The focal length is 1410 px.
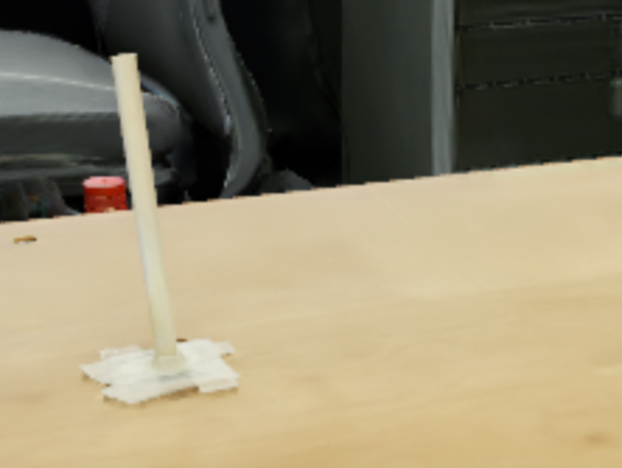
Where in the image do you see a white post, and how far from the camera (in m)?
(208,368), 0.450 m

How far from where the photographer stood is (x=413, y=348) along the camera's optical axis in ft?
1.531

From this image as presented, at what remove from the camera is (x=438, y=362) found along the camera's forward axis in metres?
0.455

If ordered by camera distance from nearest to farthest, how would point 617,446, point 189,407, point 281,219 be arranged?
point 617,446, point 189,407, point 281,219

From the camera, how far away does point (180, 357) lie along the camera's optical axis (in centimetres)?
45.2

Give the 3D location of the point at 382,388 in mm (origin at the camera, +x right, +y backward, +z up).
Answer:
(22, -439, -48)

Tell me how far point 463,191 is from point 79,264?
176 millimetres

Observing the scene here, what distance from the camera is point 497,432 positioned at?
40.6 centimetres

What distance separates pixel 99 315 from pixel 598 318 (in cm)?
17.5

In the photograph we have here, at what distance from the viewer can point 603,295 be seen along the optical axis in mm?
505

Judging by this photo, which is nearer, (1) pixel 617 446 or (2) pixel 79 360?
(1) pixel 617 446

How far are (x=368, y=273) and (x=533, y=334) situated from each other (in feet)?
0.277

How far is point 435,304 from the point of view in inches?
19.84

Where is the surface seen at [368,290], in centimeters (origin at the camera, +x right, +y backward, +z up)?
(2.1, -51.9, -2.1)

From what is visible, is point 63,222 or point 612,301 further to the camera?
point 63,222

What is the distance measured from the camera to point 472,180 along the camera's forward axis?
0.646 meters

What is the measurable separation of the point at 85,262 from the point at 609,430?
23.7cm

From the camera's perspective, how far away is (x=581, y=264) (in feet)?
1.761
